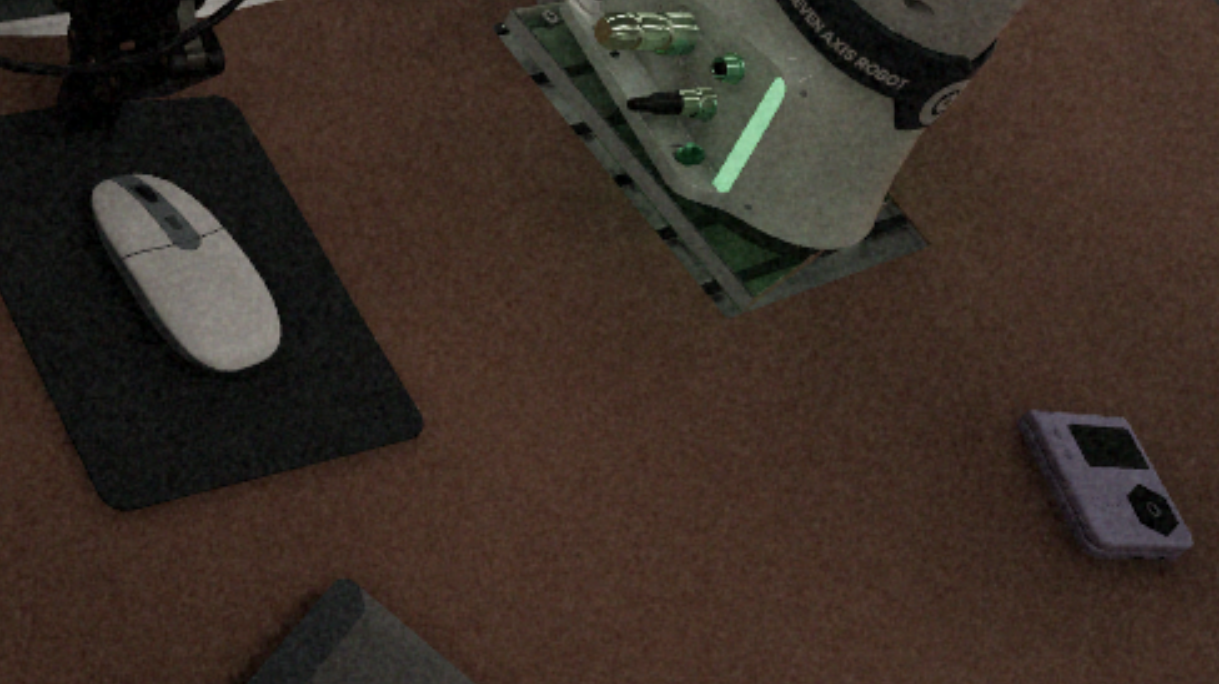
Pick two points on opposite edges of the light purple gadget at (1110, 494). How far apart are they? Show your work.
Real span ≈ 8.8 cm
Edges: (1067, 412), (1144, 559)
Apparent span = sqrt((1144 - 1067)^2 + (559 - 412)^2) = 166 px
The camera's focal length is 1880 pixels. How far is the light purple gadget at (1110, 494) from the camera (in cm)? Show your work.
Distance from the camera = focal length * real span / apparent span = 1880 * 8.8 / 166 = 99.7 cm
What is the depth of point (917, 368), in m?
1.041
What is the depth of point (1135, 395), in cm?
111.7
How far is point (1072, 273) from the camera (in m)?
1.179
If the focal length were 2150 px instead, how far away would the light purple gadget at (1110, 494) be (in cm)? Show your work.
Distance from the camera = focal length * real span / apparent span = 2150 * 8.8 / 166 = 114.0 cm
